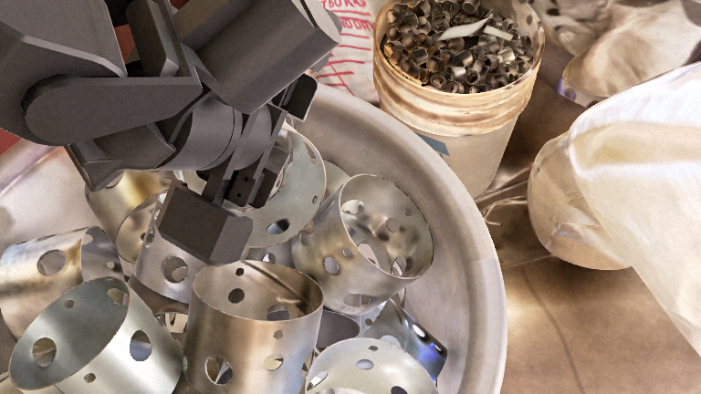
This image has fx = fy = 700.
Along the camera's optical axis, how much farther is the silver punched metal cylinder near (x=295, y=196) than pixel (x=470, y=333)? Roughly is fine. Use a full sentence.
=> Along the optical axis, the silver punched metal cylinder near (x=295, y=196) lies beyond pixel (x=470, y=333) by 9 centimeters.
Distance from camera: which is greater, pixel (x=365, y=119) or pixel (x=468, y=25)? Use a full sentence.
=> Of pixel (x=365, y=119) and pixel (x=468, y=25), the one with the larger depth is pixel (x=468, y=25).
What's the spatial distance between the silver punched metal cylinder near (x=295, y=196) and pixel (x=476, y=339)? Roughly is fine. Use a full sentence.
=> The distance from the silver punched metal cylinder near (x=295, y=196) to pixel (x=476, y=339) is 20 centimeters.
How far away does pixel (x=18, y=186) sit from the point where this was shot? Roughly is fine. Use a full sentence.
=> From the lens, pixel (x=18, y=186) is about 62 centimeters away.
i need the depth for pixel (x=464, y=111)
Roughly is fine. Use a full sentence.
=> Looking through the camera, pixel (x=464, y=111) is about 116 centimeters away.
